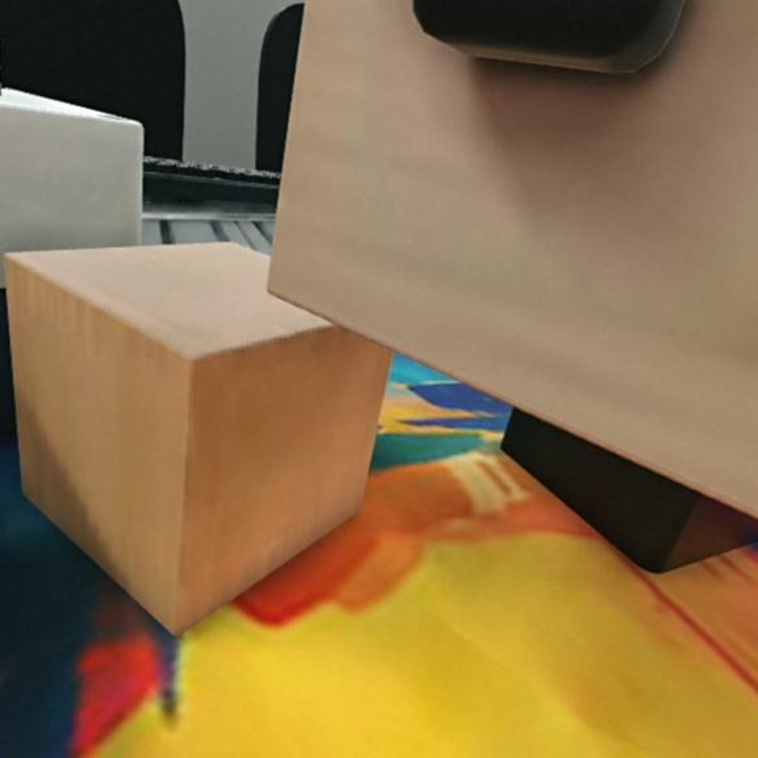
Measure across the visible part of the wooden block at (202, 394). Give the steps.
True span ~ 8.3 cm
Endpoints: (195, 243), (213, 611)
Span in the image = sqrt((213 - 195)**2 + (611 - 243)**2) = 368 px
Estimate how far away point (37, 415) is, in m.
0.12
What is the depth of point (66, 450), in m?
0.11
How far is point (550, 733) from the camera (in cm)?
10.3
